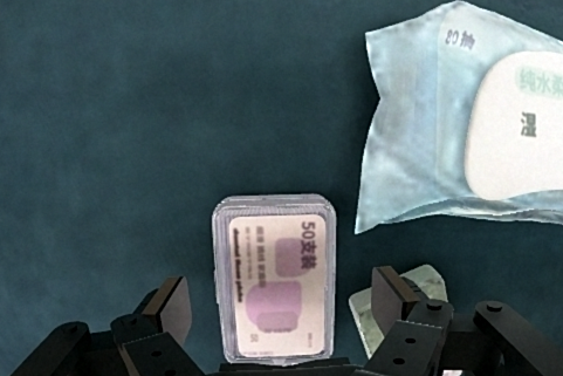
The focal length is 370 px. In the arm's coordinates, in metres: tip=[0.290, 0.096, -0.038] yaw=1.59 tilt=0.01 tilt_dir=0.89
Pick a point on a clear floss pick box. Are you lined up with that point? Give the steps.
Clear floss pick box: at (252, 261)
Going straight down, the gripper lands at: (279, 273)
Error right in the picture: about -0.012 m
Error up in the picture: about 0.006 m
Picture right, in the arm's axes = (cos(yaw), sin(yaw)) = (cos(1.59), sin(1.59)) = (-0.019, 1.000)
Picture up, in the arm's axes = (-sin(yaw), cos(yaw)) = (-1.000, -0.019)
Move = error right * picture right + error up * picture up = -0.012 * (-0.019, 1.000) + 0.006 * (-1.000, -0.019) = (-0.006, -0.012) m
New position = tip + move = (0.290, 0.096) + (-0.006, -0.012) = (0.284, 0.084) m
Distance to move = sqrt((-0.006)^2 + (-0.012)^2) = 0.013 m
Lined up (within 0.02 m)? 0.013 < 0.02, so yes
